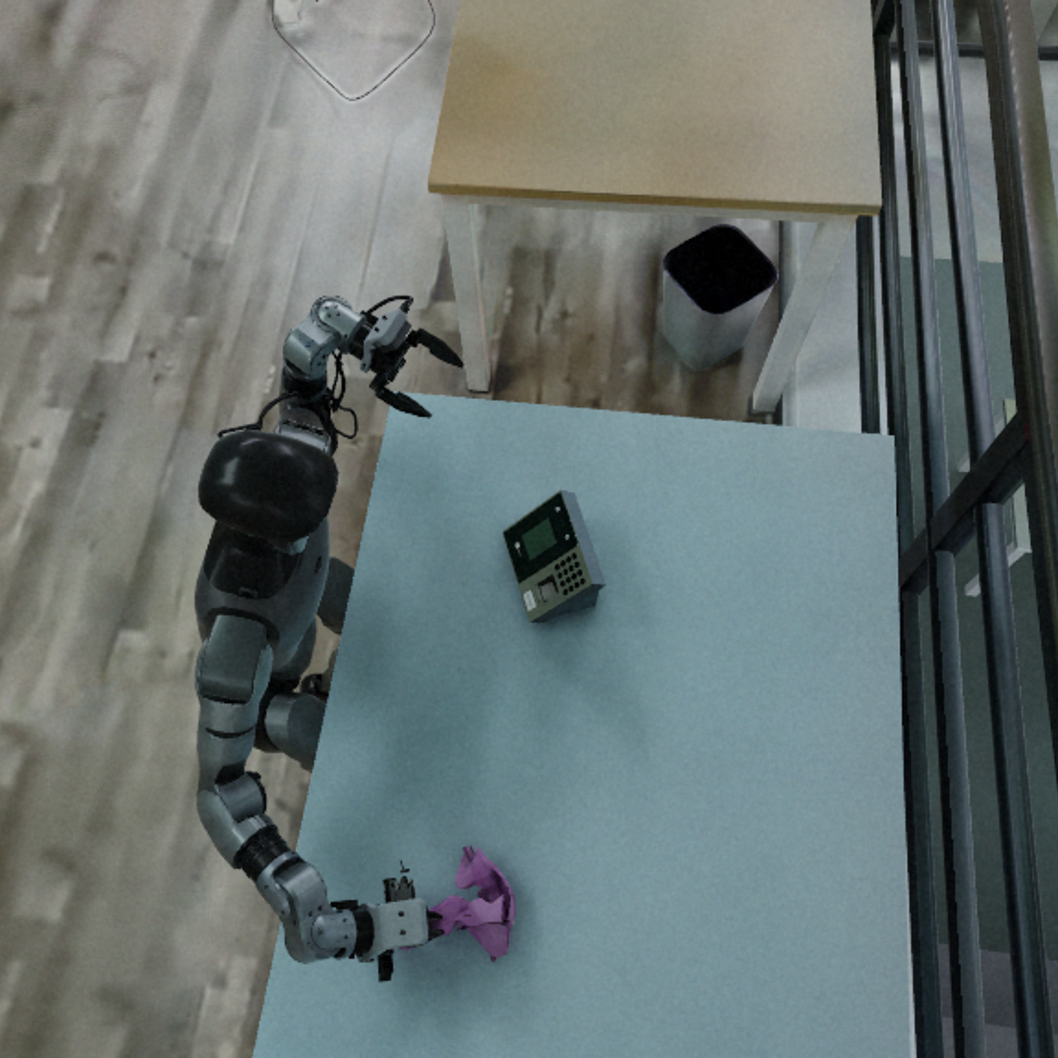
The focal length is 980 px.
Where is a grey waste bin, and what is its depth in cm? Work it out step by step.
Location: (737, 280)
Edge pixels: (666, 337), (757, 246)
Size in the image = sqrt((757 - 666)^2 + (337 - 246)^2) = 129 px
True size ≈ 31.0 cm
Depth = focal length * true size / size in the image = 980 * 31.0 / 129 = 235.5 cm
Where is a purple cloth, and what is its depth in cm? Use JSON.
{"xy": [485, 911], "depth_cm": 123.4}
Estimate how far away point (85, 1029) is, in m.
1.964
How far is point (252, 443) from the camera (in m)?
0.999
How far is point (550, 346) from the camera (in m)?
2.547
